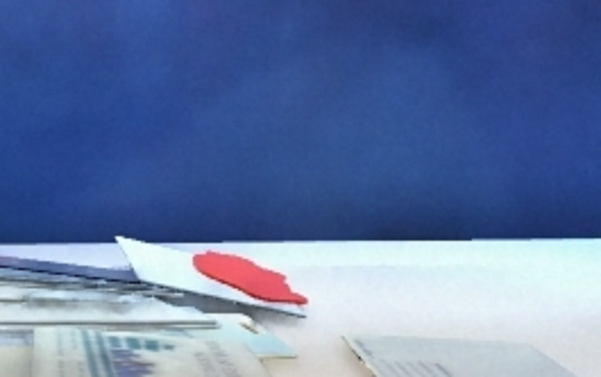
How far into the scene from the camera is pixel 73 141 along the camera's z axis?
1.649 ft

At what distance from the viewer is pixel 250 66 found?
1.793ft

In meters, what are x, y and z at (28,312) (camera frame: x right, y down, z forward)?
(-0.075, 0.034, 0.333)

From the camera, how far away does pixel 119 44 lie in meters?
0.509

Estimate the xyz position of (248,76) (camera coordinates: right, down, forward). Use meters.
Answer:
(-0.023, -0.050, 0.546)

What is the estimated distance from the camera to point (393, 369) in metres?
0.313

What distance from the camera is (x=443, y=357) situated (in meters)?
0.332

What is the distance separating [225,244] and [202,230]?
1.5 cm

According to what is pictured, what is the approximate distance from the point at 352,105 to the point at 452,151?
67mm

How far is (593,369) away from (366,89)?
0.867ft

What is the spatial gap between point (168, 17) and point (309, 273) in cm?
13.2

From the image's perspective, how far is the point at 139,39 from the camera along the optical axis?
0.514 meters

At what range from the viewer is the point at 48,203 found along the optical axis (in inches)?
19.66

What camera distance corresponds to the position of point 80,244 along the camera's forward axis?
499 mm
